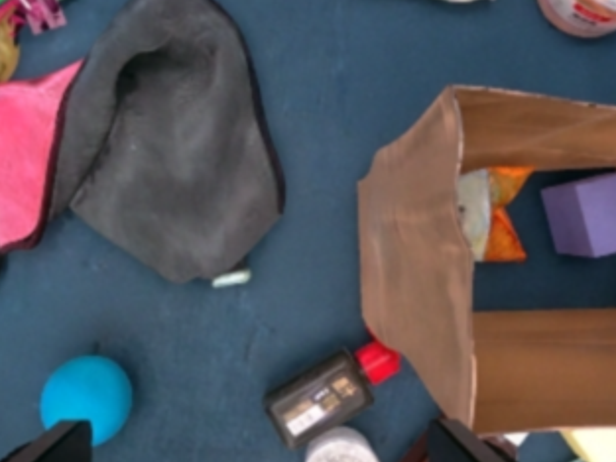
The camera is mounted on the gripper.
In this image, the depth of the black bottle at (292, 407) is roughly 38 cm.
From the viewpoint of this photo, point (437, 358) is 22 cm away.
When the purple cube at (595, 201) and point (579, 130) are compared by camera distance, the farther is the purple cube at (595, 201).
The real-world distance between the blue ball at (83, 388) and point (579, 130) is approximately 33 cm.
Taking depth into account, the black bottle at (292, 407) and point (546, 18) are 35 cm apart.
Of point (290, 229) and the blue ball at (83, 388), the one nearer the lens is the blue ball at (83, 388).
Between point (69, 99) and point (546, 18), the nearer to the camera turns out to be point (69, 99).
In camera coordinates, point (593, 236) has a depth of 36 cm.
